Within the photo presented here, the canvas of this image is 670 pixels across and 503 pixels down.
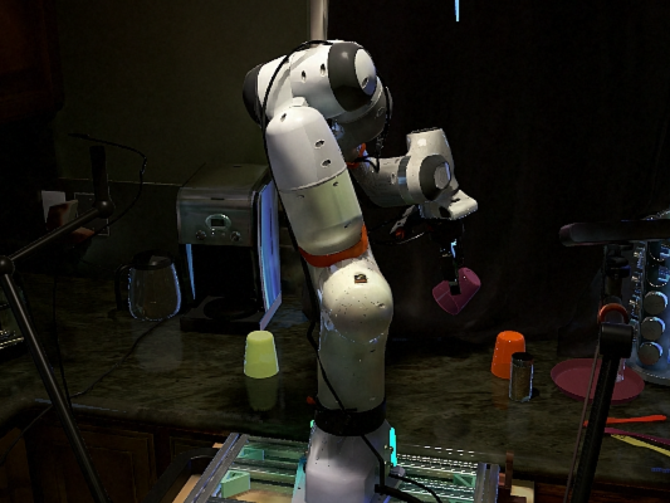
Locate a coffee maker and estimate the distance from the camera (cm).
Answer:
(235, 278), 208.1 cm

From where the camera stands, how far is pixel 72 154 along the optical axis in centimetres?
223.7

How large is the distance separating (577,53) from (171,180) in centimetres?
107.8

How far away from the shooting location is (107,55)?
2.119m

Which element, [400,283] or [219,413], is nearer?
[219,413]

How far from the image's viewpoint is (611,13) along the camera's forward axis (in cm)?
174.9

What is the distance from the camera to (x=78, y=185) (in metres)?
2.258

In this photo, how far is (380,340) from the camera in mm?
1263

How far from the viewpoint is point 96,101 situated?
216.8cm

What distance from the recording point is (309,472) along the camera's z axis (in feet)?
4.250

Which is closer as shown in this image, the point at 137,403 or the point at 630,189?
the point at 137,403

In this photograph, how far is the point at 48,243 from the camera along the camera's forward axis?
58.06 inches

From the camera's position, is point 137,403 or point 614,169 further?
point 614,169

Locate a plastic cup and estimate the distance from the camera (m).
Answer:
(446, 301), 1.727 m

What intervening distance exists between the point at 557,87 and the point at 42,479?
143.5cm

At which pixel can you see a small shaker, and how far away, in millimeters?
(516,387), 1627 millimeters

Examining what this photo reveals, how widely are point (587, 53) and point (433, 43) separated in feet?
1.142

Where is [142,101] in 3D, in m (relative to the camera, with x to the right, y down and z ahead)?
(-0.501, -0.392, 2.133)

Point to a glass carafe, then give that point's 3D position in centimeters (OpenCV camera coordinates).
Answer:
[146,278], at (-46.0, 6.6, 199.6)

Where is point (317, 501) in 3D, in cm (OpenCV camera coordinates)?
(-2.8, 39.5, 128.9)

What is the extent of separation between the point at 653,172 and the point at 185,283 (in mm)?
1116
